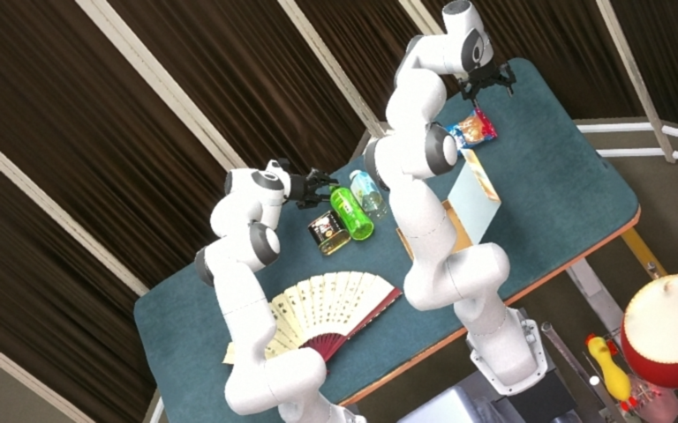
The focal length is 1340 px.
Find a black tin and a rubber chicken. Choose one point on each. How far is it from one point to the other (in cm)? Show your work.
Black tin: at (336, 237), depth: about 376.0 cm
Rubber chicken: at (613, 382), depth: about 346.0 cm
Offset across the image: about 80.5 cm
Depth offset = 376.0 - 346.0 = 30.0 cm
Distance = sqrt(offset across the image^2 + depth offset^2) = sqrt(80.5^2 + 30.0^2) = 85.9 cm
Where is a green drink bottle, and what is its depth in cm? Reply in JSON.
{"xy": [356, 214], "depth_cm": 373.8}
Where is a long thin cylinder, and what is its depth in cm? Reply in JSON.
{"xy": [552, 334], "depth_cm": 351.9}
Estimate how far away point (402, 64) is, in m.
3.209
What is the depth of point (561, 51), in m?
3.982
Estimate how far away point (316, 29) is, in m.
4.314
